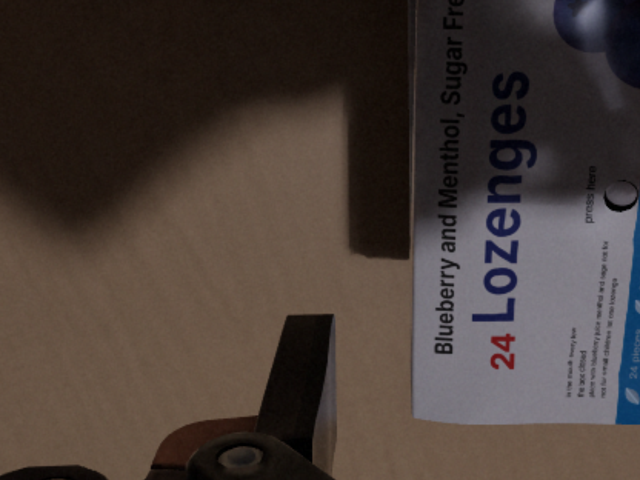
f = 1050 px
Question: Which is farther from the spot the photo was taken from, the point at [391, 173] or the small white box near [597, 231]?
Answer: The point at [391, 173]

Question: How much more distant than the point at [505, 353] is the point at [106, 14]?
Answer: About 7.2 cm

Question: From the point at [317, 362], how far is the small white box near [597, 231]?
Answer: About 10.8 cm

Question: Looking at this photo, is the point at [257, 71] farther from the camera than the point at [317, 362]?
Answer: Yes

